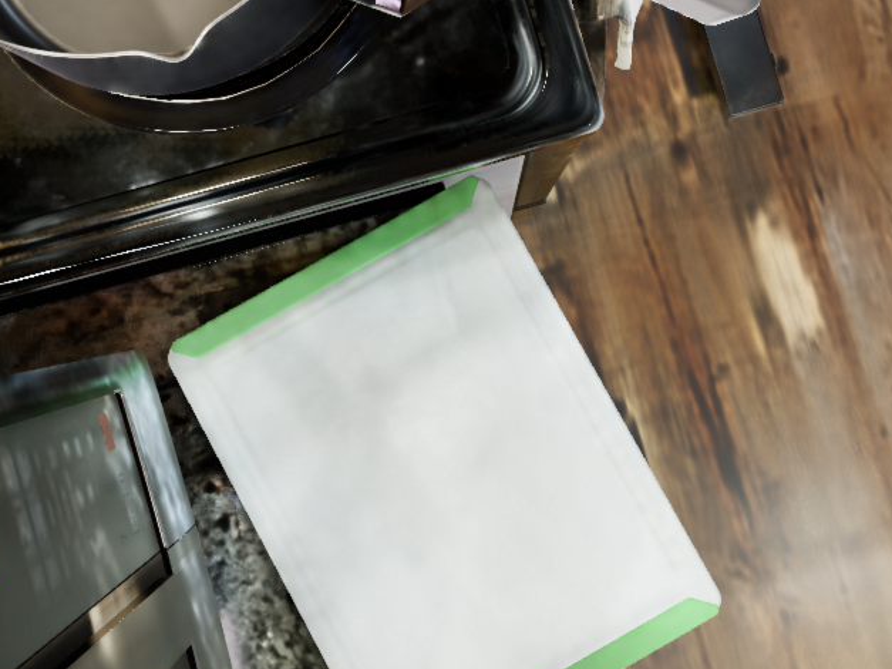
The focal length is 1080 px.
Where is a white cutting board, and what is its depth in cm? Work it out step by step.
Location: (457, 437)
Edge pixels: (279, 572), (605, 390)
Apparent size = √((605 - 279)² + (572 - 390)²) = 373 px
True size ≈ 20.0 cm
Distance from the camera = focal length · true size / apparent size = 1080 · 20.0 / 373 = 57.9 cm
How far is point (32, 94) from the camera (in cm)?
55.1
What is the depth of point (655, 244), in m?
1.45
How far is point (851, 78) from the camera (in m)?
1.47
